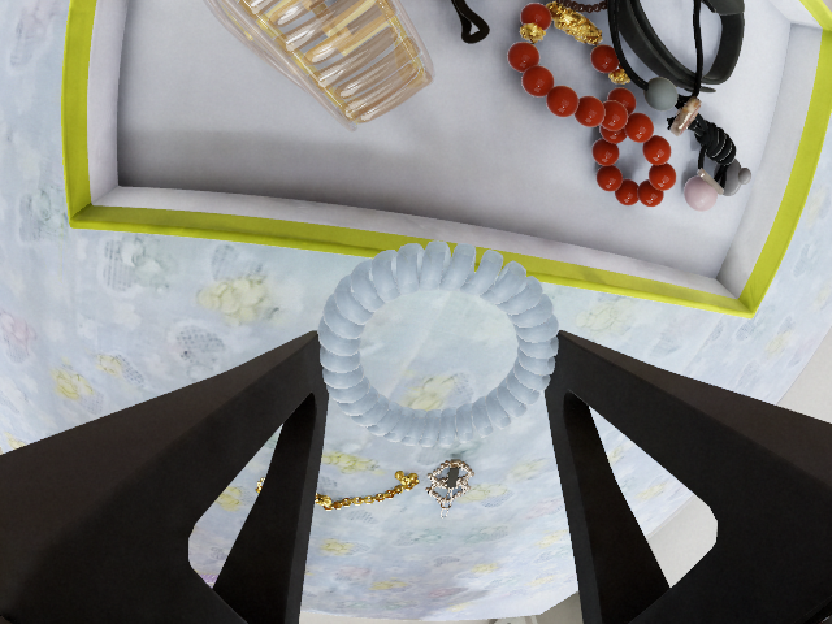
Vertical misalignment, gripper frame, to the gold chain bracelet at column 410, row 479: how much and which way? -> Down: 13.7 cm.
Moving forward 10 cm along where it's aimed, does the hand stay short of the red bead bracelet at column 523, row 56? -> No.
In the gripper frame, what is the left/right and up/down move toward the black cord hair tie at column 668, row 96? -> Right: 8.0 cm / up: 6.4 cm.
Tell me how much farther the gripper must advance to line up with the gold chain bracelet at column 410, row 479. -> ~6.9 cm.
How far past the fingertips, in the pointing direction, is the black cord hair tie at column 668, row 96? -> ~5.3 cm.
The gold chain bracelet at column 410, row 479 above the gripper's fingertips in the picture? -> No.
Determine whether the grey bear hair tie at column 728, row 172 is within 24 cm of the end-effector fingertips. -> Yes.
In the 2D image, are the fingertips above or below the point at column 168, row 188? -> Below.
